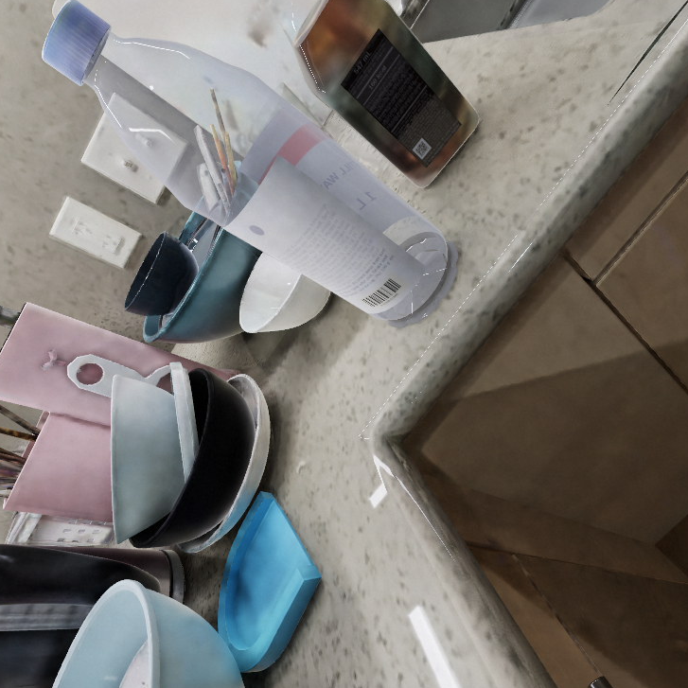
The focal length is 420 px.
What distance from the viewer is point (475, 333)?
0.284 meters

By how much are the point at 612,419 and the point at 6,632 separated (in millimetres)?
600

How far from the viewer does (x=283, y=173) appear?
8.89 inches

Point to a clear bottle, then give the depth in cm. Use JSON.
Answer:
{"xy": [244, 166], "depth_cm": 21.8}

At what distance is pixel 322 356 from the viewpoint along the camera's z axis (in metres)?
0.406

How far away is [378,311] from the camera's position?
30.5 cm

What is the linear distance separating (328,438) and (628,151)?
0.290 meters

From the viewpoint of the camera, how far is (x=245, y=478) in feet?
1.165

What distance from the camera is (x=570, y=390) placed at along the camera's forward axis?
0.395 meters

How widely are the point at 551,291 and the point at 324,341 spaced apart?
0.688ft

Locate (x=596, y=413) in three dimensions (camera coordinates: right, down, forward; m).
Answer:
(0.274, 0.075, 0.432)

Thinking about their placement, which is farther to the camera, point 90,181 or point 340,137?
point 90,181

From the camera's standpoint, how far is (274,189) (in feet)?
0.748

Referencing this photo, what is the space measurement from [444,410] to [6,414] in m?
0.423

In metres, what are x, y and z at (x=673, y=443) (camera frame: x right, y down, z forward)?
(0.448, 0.135, 0.534)

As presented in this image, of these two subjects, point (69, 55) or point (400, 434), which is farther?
point (400, 434)

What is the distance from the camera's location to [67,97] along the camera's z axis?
643 mm

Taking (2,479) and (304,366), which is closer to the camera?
(304,366)

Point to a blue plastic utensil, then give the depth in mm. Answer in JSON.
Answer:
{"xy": [252, 618], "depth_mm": 325}
